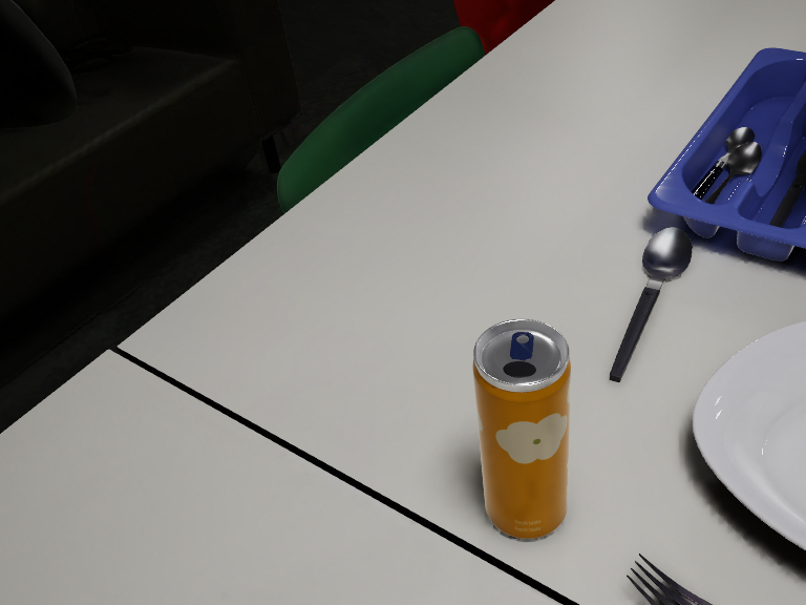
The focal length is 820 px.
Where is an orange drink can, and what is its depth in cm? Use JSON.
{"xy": [520, 484], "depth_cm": 51.6}
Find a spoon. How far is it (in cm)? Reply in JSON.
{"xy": [709, 180], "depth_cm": 82.6}
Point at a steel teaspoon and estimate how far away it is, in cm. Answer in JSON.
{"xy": [746, 163], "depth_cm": 84.9}
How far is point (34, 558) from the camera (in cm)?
59.8
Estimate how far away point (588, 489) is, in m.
0.584
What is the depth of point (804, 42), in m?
1.042
